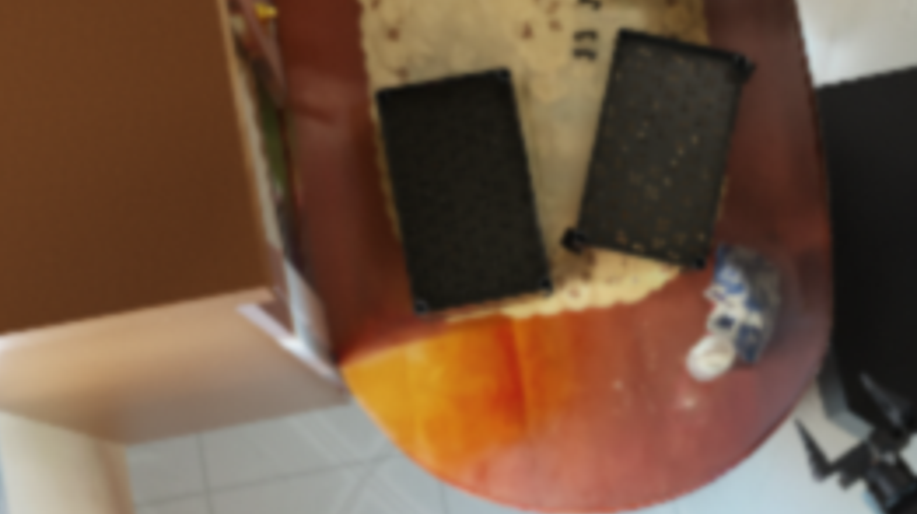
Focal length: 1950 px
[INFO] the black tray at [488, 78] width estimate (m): 0.19
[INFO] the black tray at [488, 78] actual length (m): 0.32
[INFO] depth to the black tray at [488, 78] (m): 2.70
